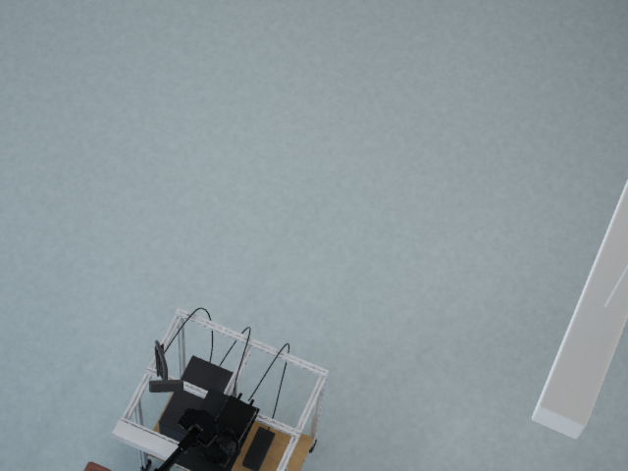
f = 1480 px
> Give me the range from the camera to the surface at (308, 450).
Roughly 491 cm.
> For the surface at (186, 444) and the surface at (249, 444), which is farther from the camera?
The surface at (249, 444).
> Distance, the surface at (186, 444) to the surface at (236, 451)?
Roughly 42 cm.
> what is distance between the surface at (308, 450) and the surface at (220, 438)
Roughly 81 cm.
